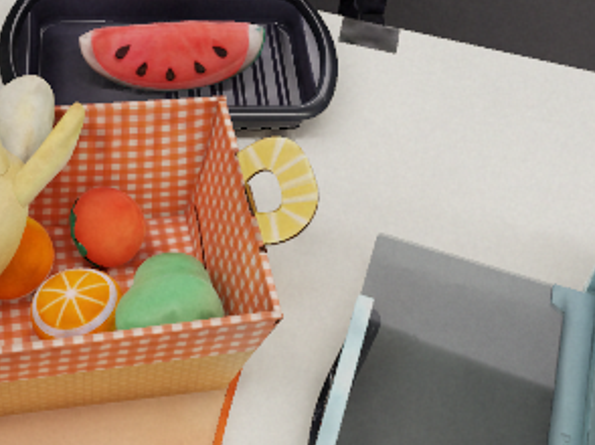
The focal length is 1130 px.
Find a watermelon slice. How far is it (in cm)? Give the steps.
Position in the image: (231, 49)
Edges: (87, 62), (260, 50)
Span in pixels = √((260 - 87)² + (62 - 50)²) = 173 px
Real span ≈ 12.9 cm
Distance = focal length × real span / span in pixels = 1130 × 12.9 / 173 = 84.3 cm
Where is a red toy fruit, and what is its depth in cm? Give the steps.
Position in the image: (104, 219)
Edges: (107, 186), (107, 266)
Span in pixels = 266 - 186 = 80 px
Real span ≈ 5.2 cm
Distance = focal length × real span / span in pixels = 1130 × 5.2 / 80 = 73.5 cm
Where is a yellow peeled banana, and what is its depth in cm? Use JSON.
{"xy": [5, 146], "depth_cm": 66.1}
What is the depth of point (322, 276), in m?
0.78
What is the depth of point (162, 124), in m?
0.74
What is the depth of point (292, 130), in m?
0.87
